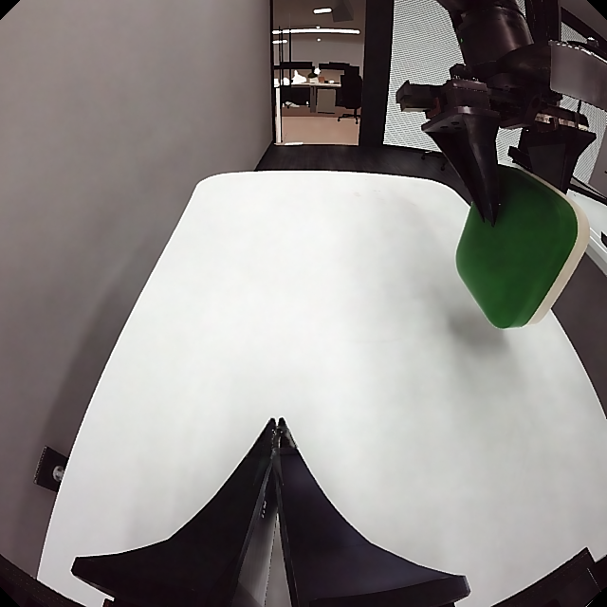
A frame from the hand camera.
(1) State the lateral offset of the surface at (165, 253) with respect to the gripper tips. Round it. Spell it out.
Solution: Left: fourteen centimetres.
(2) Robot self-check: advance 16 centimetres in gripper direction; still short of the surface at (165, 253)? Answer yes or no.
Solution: Yes.
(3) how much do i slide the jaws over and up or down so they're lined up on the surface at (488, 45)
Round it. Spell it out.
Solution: Right: twelve centimetres and up: nineteen centimetres.
